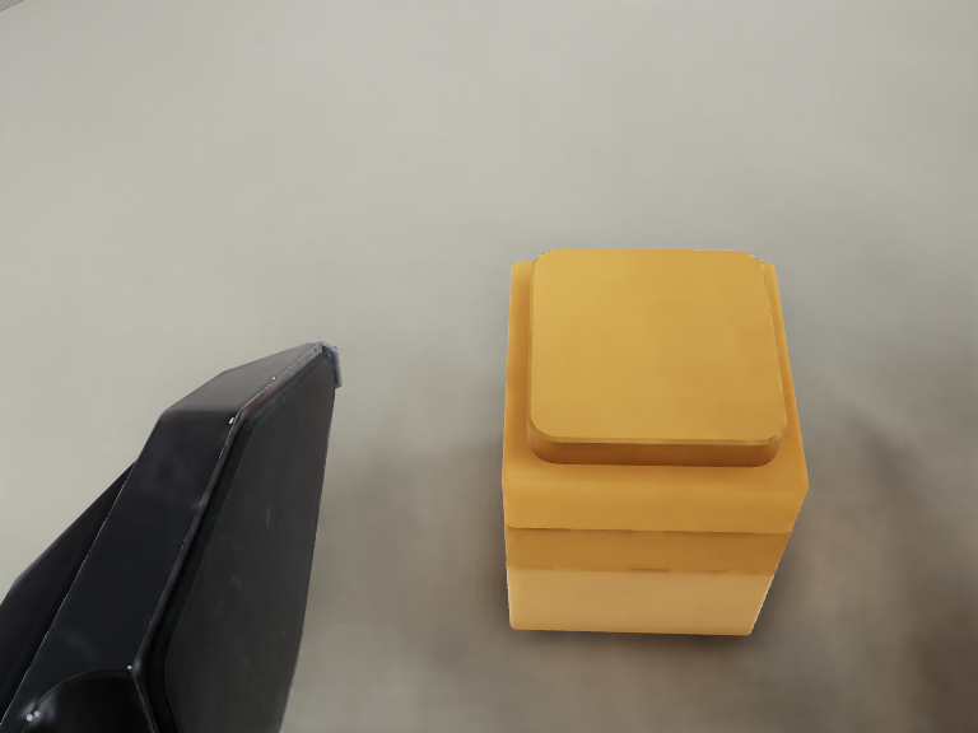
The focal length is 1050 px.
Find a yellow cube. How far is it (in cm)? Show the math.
Location: (678, 456)
Endpoints: (503, 442), (801, 442)
Size in the image = 801 - 503 = 298 px
Physical size ~ 3.1 cm
Distance = focal length * physical size / size in the image = 1050 * 3.1 / 298 = 10.9 cm
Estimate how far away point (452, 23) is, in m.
0.220
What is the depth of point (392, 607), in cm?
14.3
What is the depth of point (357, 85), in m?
0.209
